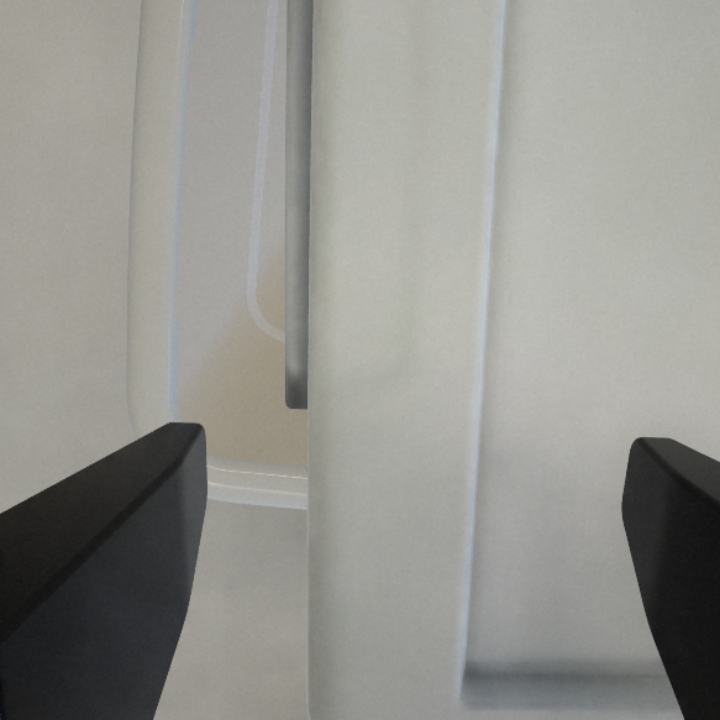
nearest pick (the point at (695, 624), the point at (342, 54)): The point at (695, 624).
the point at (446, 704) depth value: 14.5 centimetres.
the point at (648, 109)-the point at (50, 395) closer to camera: The point at (648, 109).
